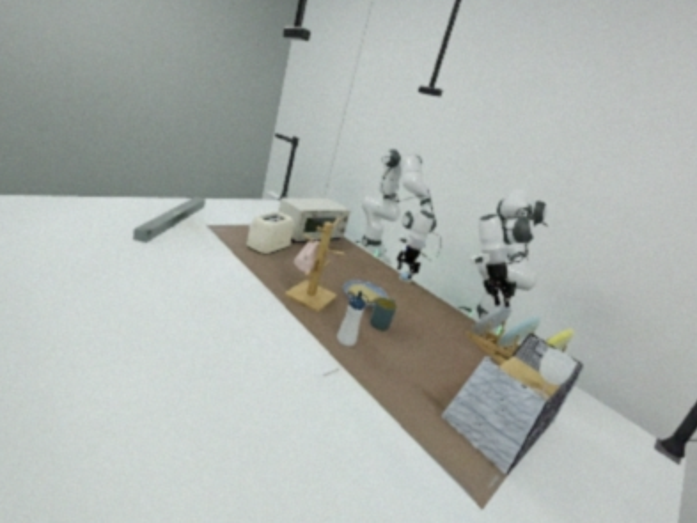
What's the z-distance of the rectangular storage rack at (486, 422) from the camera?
I'd say 0.97 m.

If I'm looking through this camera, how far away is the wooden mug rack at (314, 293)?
Roughly 1.46 m.

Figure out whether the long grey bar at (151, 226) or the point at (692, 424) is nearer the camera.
The point at (692, 424), I think.

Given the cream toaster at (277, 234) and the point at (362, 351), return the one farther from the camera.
The cream toaster at (277, 234), it's more distant.

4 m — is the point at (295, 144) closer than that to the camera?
yes

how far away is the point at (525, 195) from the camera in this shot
1.62 m from the camera.

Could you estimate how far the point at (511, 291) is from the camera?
Close to 1.37 m.

